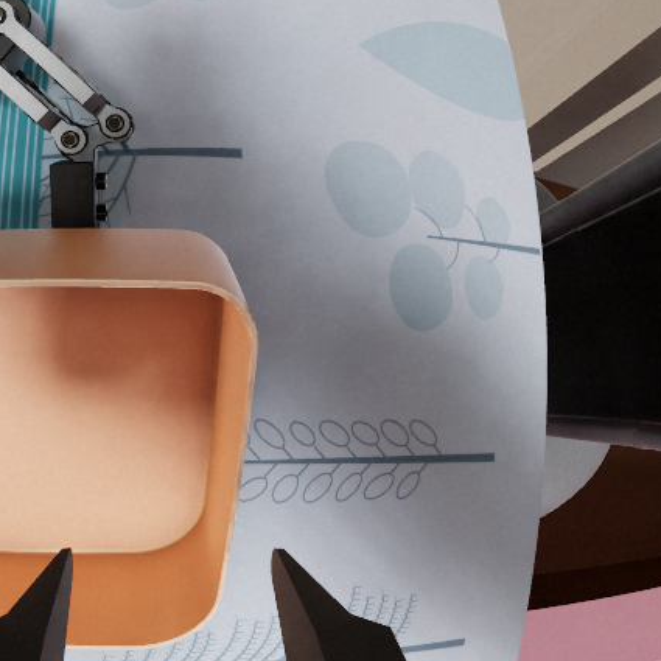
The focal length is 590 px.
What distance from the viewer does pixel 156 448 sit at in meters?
0.193

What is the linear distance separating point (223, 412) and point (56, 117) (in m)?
0.100

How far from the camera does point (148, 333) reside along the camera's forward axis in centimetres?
17.6

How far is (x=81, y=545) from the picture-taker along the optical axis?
0.201m

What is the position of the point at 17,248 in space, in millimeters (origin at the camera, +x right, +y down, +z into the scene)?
(-77, -23, 135)

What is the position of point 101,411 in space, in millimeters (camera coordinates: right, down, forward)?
(-74, 26, 181)

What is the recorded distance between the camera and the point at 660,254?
1.150ft

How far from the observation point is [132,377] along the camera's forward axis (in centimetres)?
18.0

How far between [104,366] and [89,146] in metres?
0.069

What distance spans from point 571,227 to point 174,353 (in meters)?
0.394

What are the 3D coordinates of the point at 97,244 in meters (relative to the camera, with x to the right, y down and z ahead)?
(-0.059, -0.023, 0.143)

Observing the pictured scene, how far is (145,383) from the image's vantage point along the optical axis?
0.597 ft

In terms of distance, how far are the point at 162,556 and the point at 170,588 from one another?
1.8cm

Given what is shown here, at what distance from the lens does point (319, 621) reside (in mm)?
85

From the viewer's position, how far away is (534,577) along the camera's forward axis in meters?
1.068

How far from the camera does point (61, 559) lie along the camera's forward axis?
0.095m
